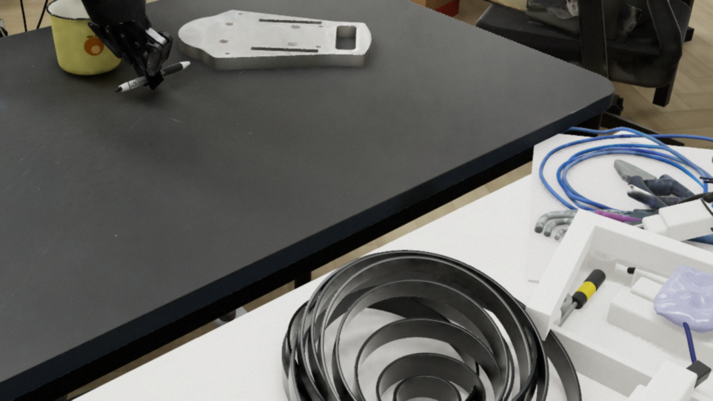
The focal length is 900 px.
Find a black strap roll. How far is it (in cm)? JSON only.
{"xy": [390, 278], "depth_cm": 81.7}
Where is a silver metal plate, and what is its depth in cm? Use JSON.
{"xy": [303, 35], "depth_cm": 134.1}
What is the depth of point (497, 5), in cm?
246.5
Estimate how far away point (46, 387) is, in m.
0.801
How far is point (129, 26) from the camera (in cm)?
110.0
